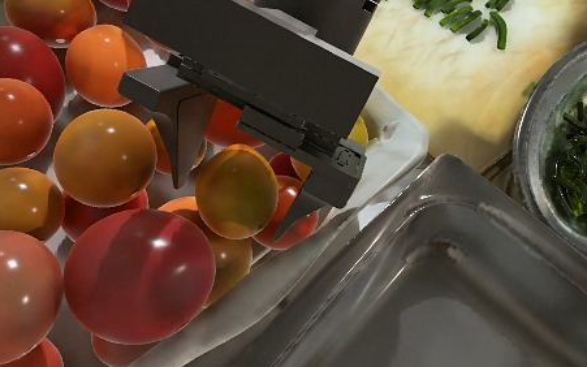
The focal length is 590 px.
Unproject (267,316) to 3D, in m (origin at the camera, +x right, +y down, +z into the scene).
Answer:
(-0.019, 0.098, 0.441)

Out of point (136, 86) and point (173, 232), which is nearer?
point (136, 86)

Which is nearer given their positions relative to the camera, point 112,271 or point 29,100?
point 112,271

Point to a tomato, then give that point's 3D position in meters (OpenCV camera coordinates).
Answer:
(116, 175), at (-0.102, -0.005, 0.346)

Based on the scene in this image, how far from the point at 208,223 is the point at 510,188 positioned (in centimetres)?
28.2

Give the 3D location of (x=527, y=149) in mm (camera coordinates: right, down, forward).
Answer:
(195, -29, 479)

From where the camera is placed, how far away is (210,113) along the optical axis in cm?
36.2

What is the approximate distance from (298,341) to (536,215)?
217 mm

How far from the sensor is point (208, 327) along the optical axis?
0.332m

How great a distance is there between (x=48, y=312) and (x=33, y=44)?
8.25 inches

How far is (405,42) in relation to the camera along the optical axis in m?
0.547

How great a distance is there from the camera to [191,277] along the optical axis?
307mm

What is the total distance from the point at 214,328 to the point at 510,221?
230 millimetres

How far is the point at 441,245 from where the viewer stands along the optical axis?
0.467 metres

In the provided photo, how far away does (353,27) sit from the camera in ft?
0.903

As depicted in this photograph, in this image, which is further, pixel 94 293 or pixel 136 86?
pixel 94 293

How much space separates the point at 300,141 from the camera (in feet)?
0.853

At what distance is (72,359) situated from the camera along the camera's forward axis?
40.1 centimetres
